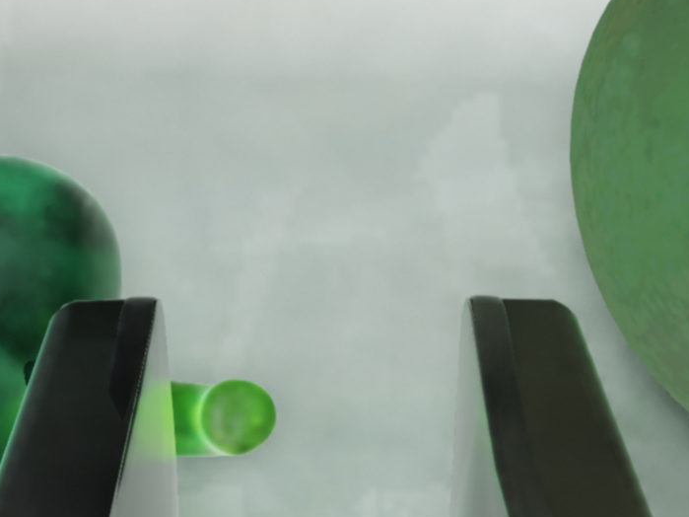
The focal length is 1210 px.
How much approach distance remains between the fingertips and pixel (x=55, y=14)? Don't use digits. One hundred twenty-seven millimetres
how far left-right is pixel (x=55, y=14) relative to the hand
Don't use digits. Forty-one millimetres left
